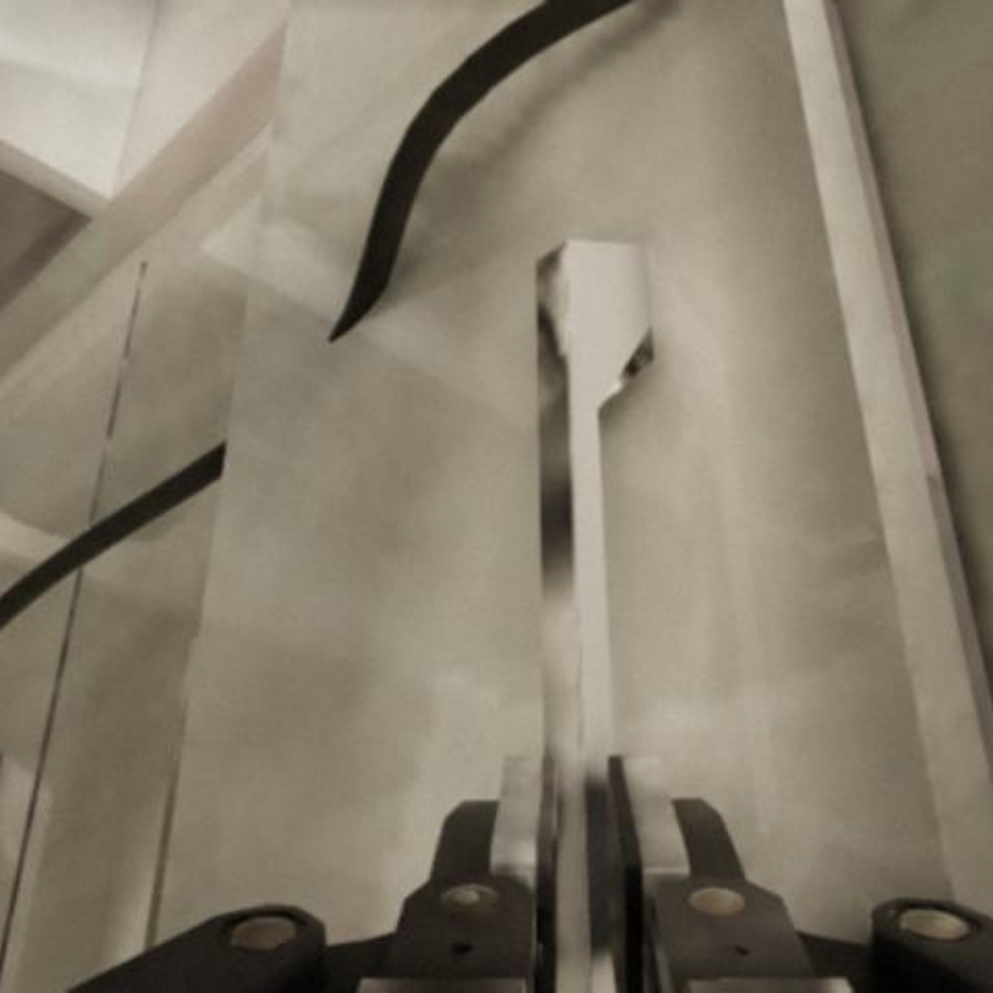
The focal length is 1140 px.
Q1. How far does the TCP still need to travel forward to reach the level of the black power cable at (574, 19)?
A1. 3.8 inches.

